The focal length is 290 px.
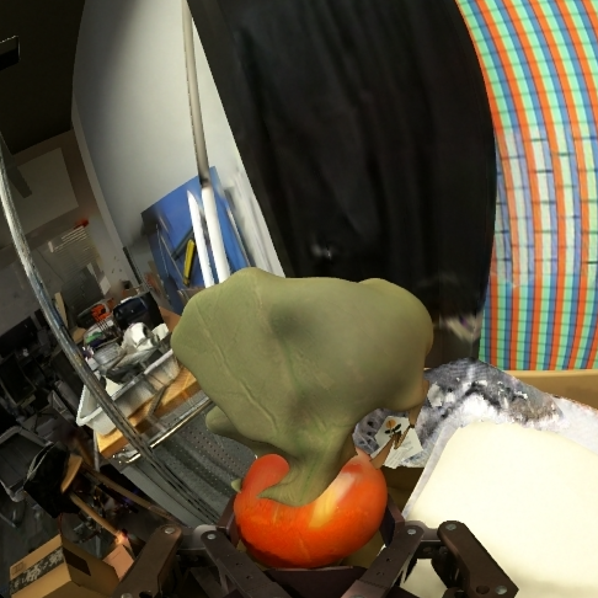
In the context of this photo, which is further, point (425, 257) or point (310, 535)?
point (425, 257)

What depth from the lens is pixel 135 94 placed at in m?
1.04

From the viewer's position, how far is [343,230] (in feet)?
1.61

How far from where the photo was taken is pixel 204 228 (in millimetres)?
1035

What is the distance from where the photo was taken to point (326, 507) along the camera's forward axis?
0.11m

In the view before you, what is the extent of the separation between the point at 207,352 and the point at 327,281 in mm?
62

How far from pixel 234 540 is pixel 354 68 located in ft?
1.67

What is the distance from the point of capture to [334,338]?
0.375ft

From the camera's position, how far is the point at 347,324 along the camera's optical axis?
11.5 cm

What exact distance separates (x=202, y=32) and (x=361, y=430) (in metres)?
0.76

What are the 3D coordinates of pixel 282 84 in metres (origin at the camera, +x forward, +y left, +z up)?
(0.402, 0.029, 0.360)

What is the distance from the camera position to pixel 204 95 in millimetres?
735

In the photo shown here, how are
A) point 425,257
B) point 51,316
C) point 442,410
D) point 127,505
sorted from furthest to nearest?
point 127,505 > point 51,316 > point 425,257 > point 442,410

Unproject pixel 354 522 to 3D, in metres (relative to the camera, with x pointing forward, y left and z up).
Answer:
(0.108, -0.026, -0.104)

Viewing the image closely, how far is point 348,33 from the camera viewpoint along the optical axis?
11.54 inches

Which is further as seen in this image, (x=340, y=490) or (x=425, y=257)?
(x=425, y=257)

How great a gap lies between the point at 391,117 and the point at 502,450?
1.307 feet

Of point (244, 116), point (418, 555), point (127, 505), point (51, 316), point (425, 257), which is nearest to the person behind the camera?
point (418, 555)

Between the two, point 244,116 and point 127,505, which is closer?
point 244,116

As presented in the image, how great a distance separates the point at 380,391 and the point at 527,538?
16.8 centimetres

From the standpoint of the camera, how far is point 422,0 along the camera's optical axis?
188 mm

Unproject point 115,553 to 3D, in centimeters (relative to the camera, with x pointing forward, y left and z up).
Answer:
(64.7, 68.8, -94.7)

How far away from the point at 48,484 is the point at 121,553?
370 mm
